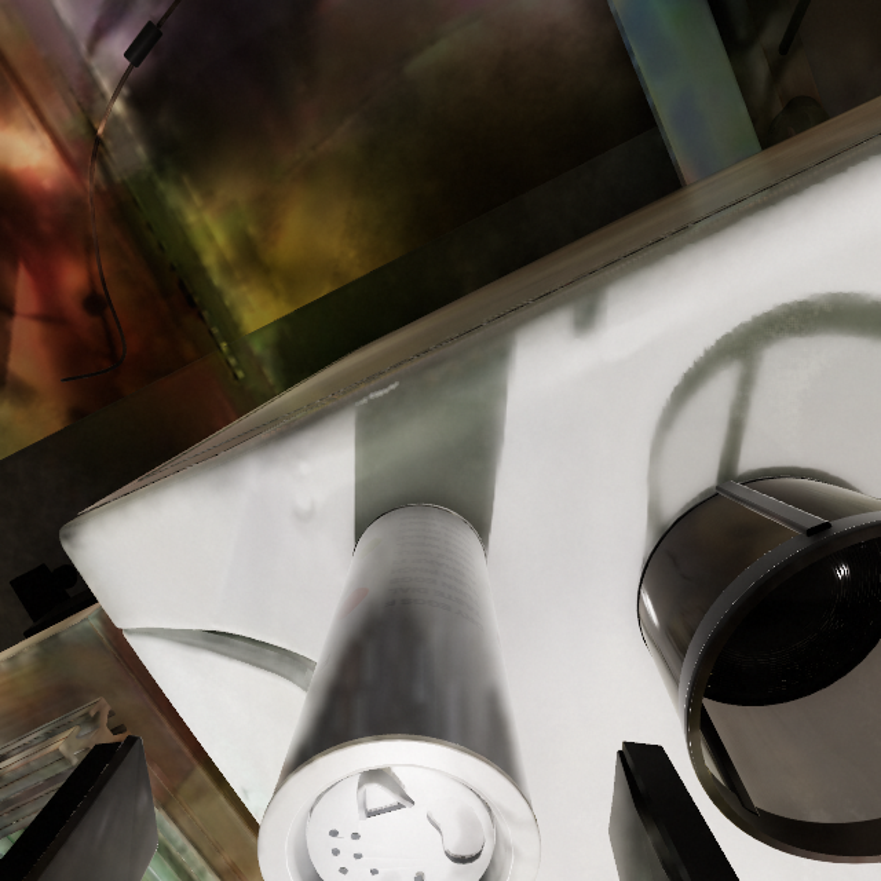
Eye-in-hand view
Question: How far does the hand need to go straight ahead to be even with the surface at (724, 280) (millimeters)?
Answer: That'd be 70 mm.

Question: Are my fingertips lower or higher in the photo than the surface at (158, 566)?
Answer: The fingertips are lower in the photo.

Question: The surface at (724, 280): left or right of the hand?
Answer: The answer is right.

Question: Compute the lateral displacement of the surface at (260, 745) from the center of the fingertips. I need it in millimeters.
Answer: My estimate is 68 mm to the left.

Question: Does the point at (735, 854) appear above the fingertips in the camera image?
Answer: No.

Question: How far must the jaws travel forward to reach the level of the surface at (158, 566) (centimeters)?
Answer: About 11.3 cm along the axis.

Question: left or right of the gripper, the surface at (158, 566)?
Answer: Left, I think.

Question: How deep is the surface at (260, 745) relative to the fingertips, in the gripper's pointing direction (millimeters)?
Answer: 113 mm forward.

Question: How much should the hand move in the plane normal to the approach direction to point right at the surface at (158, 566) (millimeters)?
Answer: It's 101 mm to the left and 25 mm down.

